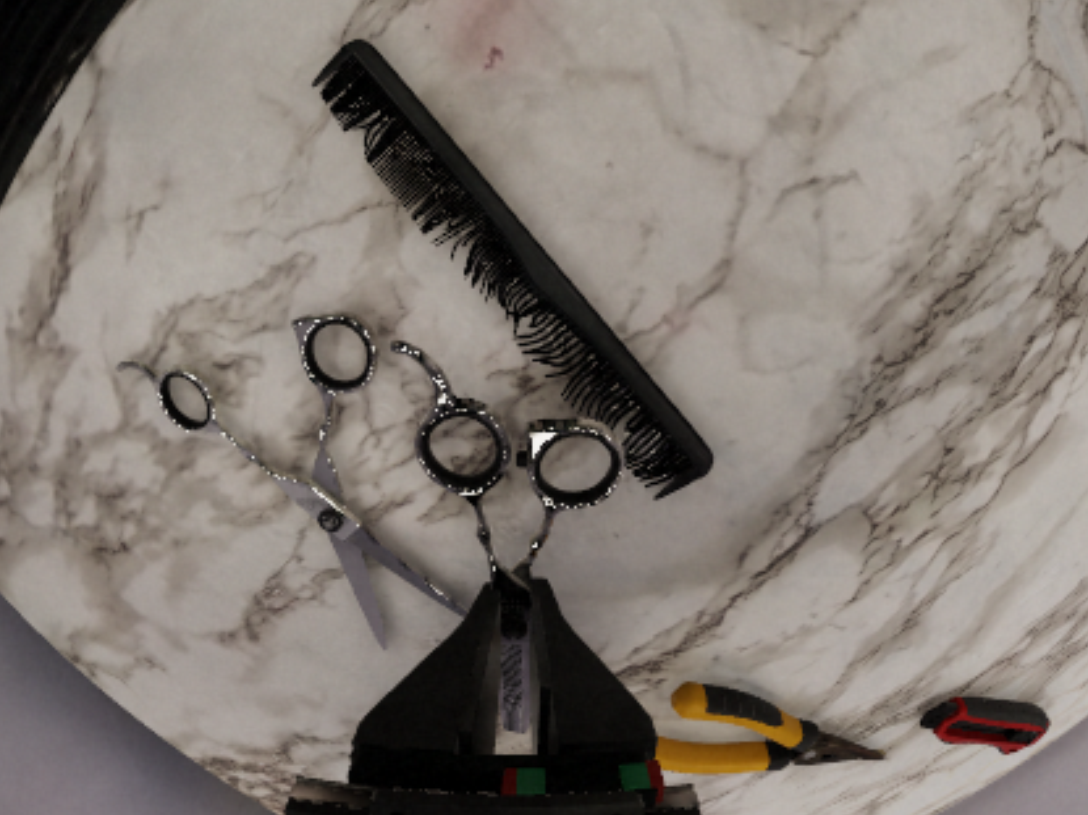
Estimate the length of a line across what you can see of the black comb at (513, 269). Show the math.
Real size ≈ 2.0 cm
Edge pixels: (487, 291), (541, 246)
Size in pixels = √((541 - 487)² + (291 - 246)²) = 70 px
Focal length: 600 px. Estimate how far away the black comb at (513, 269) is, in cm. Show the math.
Depth = focal length · real size / size in pixels = 600 · 2.0 / 70 = 17.1 cm
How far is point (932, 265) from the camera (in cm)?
16.4
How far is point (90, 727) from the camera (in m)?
0.294
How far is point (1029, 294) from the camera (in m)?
0.164
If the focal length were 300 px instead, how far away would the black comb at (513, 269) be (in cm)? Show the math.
Depth = focal length · real size / size in pixels = 300 · 2.0 / 70 = 8.6 cm
